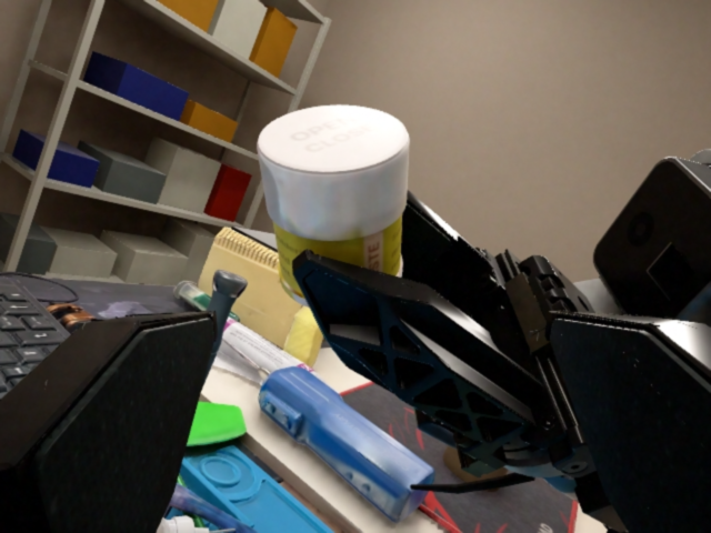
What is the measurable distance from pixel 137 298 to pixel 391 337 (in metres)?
0.439

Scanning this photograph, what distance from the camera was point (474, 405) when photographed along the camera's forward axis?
5.15 inches

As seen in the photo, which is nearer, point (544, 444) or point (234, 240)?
point (544, 444)

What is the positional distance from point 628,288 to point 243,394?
0.973ft

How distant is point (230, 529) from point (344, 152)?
0.192 m

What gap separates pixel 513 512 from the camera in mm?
368

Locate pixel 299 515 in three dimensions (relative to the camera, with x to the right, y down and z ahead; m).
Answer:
(-0.032, 0.140, 0.284)

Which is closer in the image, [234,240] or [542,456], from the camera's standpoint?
[542,456]

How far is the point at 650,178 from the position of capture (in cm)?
14.9

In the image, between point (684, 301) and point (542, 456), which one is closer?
point (684, 301)

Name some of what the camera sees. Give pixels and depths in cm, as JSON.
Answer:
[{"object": "green syringe", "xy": [187, 290], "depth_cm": 52.7}]

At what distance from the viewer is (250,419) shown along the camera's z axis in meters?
0.350

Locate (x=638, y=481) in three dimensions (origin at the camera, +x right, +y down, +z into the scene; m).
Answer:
(0.036, 0.028, 0.065)

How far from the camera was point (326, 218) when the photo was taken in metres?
0.108

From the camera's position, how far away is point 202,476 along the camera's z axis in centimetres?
26.9

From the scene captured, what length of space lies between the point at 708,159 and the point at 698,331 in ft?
0.364

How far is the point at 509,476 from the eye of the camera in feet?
0.657

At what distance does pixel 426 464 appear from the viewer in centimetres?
31.4
